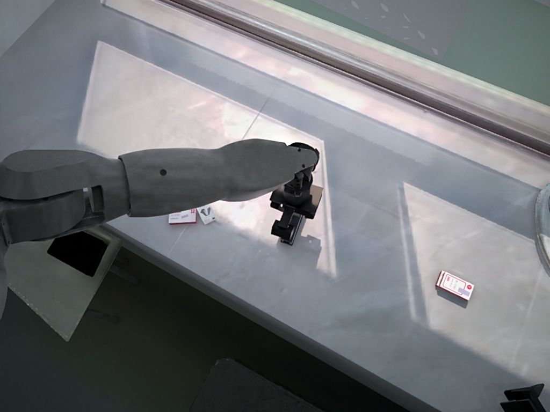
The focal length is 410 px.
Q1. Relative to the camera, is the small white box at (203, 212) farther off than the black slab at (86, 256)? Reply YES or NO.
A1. NO

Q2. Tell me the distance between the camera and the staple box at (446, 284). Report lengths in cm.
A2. 92.5 cm

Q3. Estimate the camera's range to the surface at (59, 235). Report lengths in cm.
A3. 55.6 cm

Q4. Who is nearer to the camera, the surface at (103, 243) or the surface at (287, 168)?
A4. the surface at (287, 168)

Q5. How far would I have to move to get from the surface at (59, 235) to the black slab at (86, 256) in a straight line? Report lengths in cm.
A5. 78.1 cm

